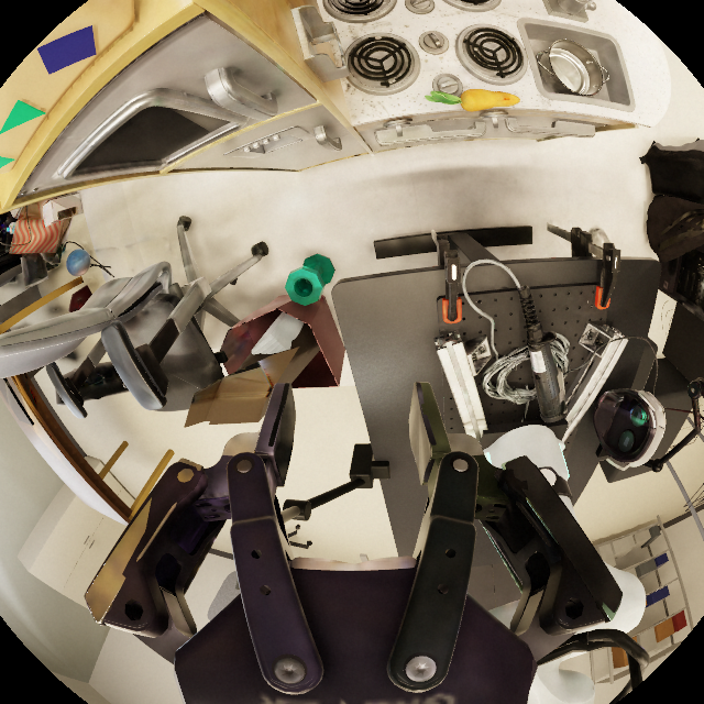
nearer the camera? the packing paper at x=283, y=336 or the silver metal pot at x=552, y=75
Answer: Weighing the packing paper at x=283, y=336 against the silver metal pot at x=552, y=75 for camera distance, the nearer is the silver metal pot.
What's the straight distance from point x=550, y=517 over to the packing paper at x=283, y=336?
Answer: A straight line from point x=550, y=517 to the packing paper at x=283, y=336 would be 87.2 cm long.
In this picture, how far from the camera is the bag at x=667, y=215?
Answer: The camera depth at the bag at x=667, y=215 is 61.7 cm.
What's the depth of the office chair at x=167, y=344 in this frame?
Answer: Along the camera's viewing axis, the office chair at x=167, y=344 is 65.5 cm out.
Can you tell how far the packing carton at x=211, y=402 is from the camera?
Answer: In camera coordinates, the packing carton at x=211, y=402 has a depth of 85.3 cm.
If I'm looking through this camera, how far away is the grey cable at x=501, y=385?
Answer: The distance from the camera to the grey cable at x=501, y=385 is 45.6 cm.
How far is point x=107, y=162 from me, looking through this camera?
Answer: From where the picture was taken, point x=107, y=162 is about 19.4 cm away.
